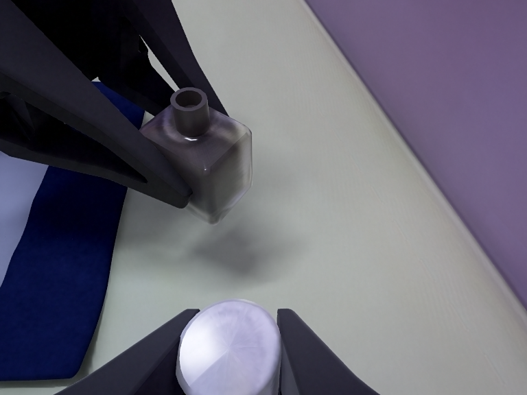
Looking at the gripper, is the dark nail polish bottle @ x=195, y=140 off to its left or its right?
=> left
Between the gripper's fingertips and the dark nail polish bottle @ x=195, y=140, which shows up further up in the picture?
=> the dark nail polish bottle @ x=195, y=140
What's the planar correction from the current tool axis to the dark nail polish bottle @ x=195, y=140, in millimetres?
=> left 17, up 29
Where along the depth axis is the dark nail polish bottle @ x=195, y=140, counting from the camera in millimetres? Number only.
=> 125
